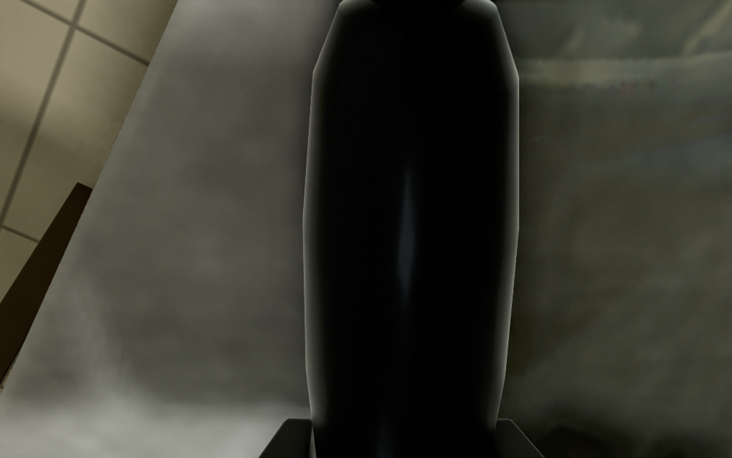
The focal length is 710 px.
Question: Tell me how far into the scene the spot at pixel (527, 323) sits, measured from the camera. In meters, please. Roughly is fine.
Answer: Close to 0.10 m.

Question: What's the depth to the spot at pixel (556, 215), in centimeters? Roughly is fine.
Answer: Approximately 9 cm.

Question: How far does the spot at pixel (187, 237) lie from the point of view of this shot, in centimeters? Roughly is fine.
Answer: 9 cm.

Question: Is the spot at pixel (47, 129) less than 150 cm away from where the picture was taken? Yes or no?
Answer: yes

